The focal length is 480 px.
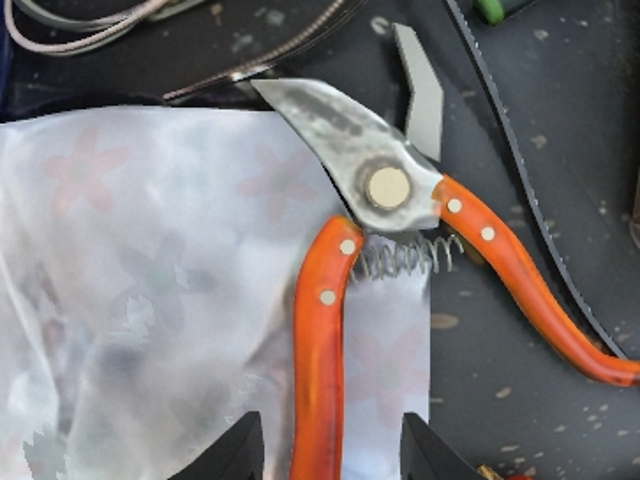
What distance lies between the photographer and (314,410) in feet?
0.49

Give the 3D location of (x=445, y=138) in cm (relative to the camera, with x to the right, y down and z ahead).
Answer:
(4.8, -4.0, 18.0)

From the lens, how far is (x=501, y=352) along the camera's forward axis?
0.582ft

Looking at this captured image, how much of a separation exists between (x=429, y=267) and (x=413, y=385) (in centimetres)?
4.6

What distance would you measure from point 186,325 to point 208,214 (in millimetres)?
39

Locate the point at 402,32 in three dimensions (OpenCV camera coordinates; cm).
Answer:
(3.0, -7.9, 16.8)

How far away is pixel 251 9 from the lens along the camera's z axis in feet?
0.60

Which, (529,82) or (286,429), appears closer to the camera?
(286,429)

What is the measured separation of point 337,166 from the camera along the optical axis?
163 mm

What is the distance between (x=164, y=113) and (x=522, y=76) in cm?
14.1

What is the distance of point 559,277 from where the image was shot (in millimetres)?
173

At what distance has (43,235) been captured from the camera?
6.06 inches

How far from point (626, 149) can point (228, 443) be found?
7.67 inches

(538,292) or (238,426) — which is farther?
(538,292)

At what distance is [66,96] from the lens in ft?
0.61

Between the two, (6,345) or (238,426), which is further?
(6,345)

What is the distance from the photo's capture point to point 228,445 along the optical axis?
85 mm
